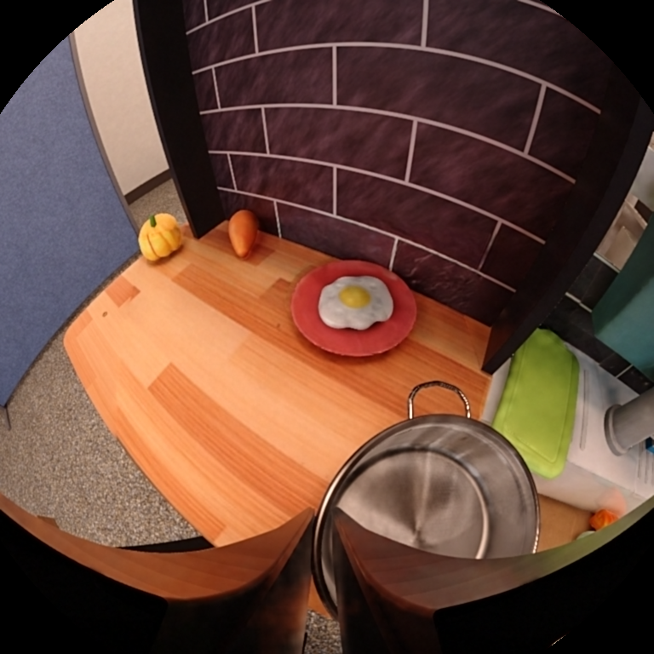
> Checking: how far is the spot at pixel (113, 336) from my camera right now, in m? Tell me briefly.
Roughly 0.200 meters.
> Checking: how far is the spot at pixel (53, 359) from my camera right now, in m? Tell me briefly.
Roughly 0.769 meters.
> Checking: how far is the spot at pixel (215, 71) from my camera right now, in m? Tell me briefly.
Roughly 0.144 meters.
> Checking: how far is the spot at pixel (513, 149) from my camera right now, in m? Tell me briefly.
Roughly 0.100 meters.
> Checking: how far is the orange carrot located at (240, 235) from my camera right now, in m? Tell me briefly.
Roughly 0.246 meters.
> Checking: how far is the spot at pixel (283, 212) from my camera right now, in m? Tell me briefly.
Roughly 0.241 meters.
